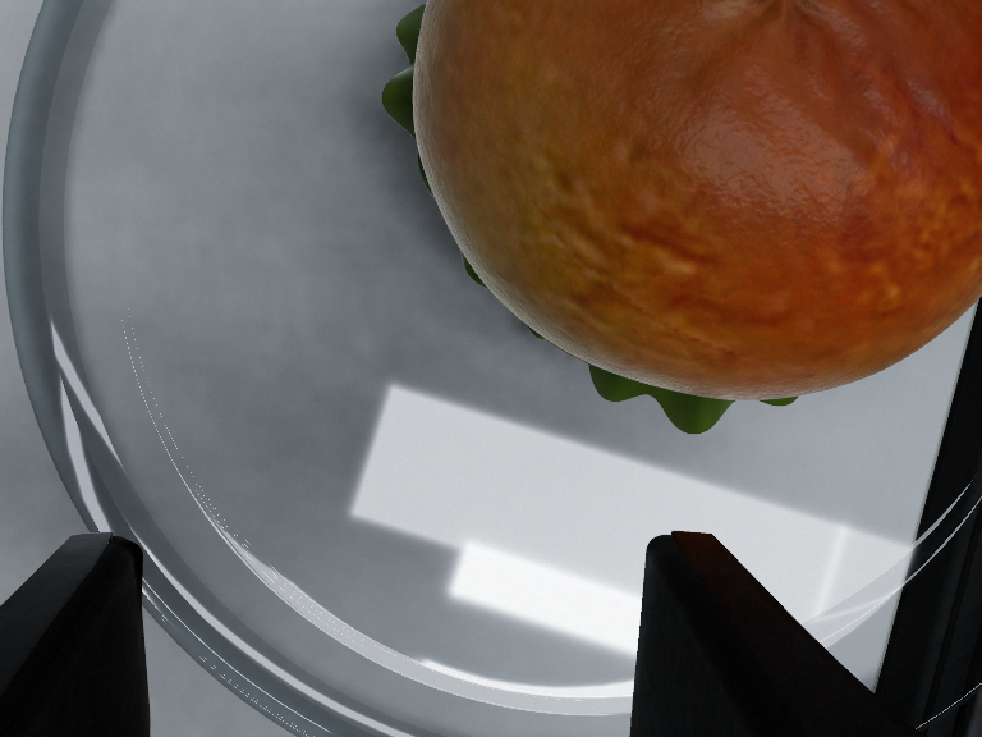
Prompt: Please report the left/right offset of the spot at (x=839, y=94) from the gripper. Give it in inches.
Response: 2.4 inches to the right

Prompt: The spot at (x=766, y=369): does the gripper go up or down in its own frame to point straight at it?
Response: down

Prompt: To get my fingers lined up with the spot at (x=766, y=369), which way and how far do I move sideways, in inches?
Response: 2.2 inches to the right

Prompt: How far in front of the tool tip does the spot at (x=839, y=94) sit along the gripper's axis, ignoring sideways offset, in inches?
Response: 3.0 inches

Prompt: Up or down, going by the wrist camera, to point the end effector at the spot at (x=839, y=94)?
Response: up

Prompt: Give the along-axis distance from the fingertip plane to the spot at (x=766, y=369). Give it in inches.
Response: 3.0 inches

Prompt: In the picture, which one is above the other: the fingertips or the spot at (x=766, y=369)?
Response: the spot at (x=766, y=369)

